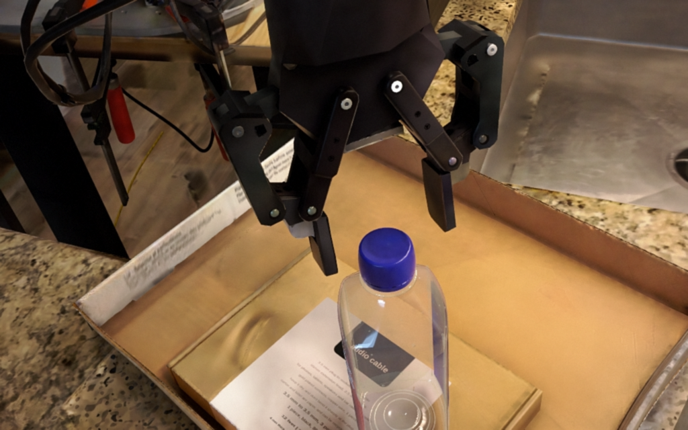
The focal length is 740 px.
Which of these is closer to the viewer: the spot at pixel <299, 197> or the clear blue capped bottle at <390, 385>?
spot at pixel <299, 197>
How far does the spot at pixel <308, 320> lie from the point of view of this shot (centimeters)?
58.8
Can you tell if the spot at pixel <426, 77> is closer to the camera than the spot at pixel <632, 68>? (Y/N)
Y
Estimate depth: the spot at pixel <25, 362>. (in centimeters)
62.6
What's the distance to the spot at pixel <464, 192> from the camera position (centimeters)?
69.1
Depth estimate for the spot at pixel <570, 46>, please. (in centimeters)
113.8
